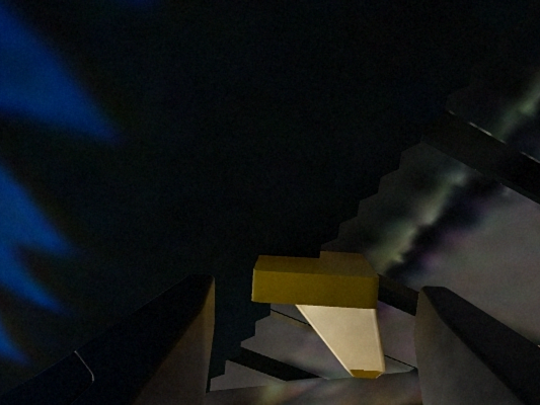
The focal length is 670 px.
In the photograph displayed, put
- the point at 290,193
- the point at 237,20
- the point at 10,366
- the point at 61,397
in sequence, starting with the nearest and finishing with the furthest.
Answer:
1. the point at 61,397
2. the point at 237,20
3. the point at 290,193
4. the point at 10,366

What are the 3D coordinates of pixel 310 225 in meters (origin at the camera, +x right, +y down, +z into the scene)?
(0.007, 0.004, 0.118)

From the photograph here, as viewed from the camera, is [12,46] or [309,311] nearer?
[12,46]

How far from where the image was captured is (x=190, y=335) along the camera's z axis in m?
0.090

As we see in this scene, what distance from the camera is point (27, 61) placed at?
0.106 meters

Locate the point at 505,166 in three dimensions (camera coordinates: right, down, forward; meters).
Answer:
(0.046, -0.007, 0.129)

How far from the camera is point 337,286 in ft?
0.343

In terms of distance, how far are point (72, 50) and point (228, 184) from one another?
33 millimetres

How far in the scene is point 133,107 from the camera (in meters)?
0.105

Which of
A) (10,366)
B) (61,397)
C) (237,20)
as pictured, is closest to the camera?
(61,397)

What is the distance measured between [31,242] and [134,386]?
2.69 inches

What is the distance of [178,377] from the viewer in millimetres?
85

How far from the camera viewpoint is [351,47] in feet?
0.307

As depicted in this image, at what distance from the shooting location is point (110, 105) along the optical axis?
10.6cm

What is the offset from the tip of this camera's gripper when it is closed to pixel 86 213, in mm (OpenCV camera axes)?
(-40, -16, 6)

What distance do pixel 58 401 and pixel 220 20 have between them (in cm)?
5.4

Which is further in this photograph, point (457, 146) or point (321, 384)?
point (321, 384)

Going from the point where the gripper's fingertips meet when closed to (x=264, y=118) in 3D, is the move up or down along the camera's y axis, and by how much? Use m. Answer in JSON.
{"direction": "up", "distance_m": 0.031}

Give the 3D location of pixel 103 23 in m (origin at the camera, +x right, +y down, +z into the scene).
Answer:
(-0.024, -0.026, 0.098)

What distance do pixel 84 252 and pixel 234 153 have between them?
3.7 cm

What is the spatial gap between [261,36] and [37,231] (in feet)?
0.201

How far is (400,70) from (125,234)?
0.186ft

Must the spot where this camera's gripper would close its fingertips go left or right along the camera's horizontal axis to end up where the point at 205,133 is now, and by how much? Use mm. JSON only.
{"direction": "left", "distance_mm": 18}

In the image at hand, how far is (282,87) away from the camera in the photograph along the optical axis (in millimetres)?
99

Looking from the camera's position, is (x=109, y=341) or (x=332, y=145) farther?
(x=332, y=145)

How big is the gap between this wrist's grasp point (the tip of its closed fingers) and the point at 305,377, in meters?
0.073

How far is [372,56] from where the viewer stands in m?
0.094
